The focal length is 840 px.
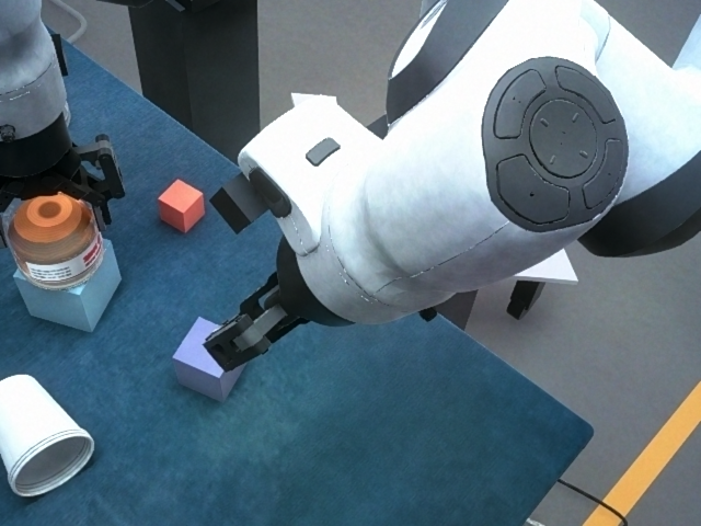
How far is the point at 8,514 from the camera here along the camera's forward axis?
733mm

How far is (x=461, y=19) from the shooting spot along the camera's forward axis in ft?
1.264

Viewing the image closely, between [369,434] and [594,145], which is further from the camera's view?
[369,434]

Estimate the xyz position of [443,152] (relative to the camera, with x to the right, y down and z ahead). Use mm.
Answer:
(37, -44, 335)

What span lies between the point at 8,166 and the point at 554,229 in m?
0.484

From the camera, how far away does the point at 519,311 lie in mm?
1708

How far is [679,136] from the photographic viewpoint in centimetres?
40.8

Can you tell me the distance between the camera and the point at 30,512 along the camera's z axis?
73.5 centimetres

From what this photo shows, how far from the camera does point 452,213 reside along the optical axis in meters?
0.338

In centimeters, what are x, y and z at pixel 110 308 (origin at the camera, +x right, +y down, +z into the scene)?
(-24.9, 4.7, 86.6)

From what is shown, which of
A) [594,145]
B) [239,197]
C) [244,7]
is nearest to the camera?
[594,145]

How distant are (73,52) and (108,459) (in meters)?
0.581

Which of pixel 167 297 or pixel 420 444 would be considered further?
pixel 167 297

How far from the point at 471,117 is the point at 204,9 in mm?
959

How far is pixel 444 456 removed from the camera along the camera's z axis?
0.794 metres

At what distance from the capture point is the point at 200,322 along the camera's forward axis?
80.5cm

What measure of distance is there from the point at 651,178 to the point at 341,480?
0.464 meters
